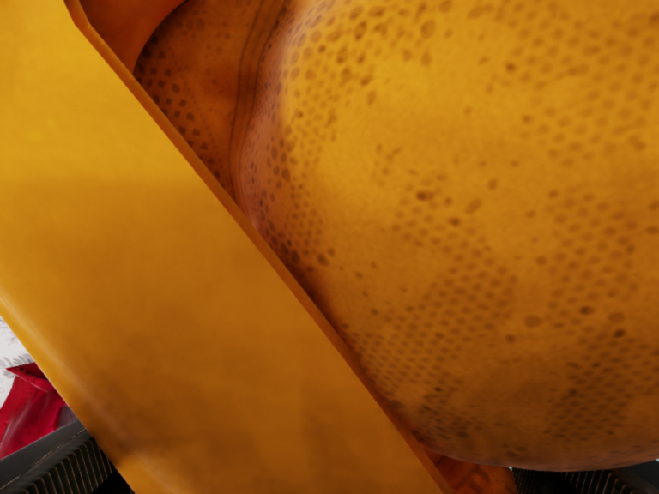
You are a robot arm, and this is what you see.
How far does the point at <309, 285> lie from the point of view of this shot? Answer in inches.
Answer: approximately 2.2 inches
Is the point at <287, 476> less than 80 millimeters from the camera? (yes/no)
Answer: yes
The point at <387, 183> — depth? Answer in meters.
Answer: approximately 0.044 meters
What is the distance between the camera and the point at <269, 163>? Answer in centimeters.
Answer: approximately 6.1 centimeters
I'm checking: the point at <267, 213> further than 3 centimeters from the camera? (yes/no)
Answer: yes
